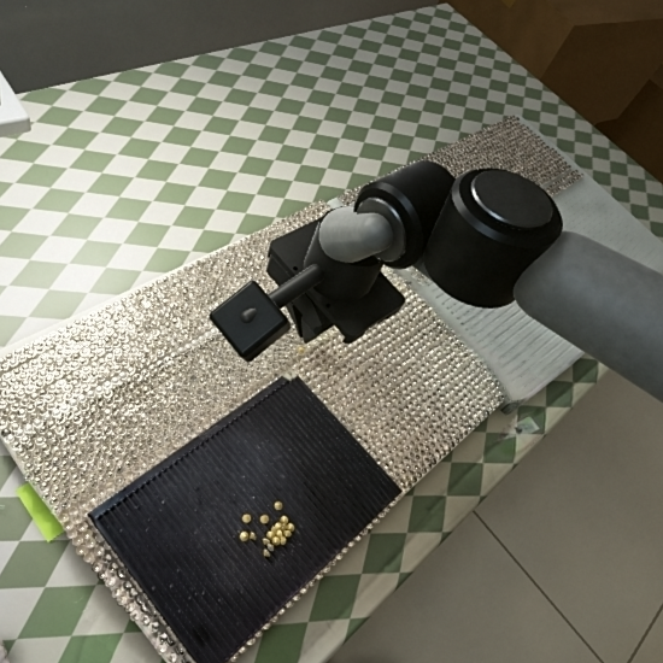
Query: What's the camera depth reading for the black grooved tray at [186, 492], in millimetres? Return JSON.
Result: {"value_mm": 451}
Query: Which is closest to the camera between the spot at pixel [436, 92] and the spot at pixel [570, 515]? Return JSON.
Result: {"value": "spot at pixel [436, 92]"}
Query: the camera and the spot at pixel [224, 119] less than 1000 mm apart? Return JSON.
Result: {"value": true}
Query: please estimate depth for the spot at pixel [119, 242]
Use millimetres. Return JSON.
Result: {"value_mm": 589}
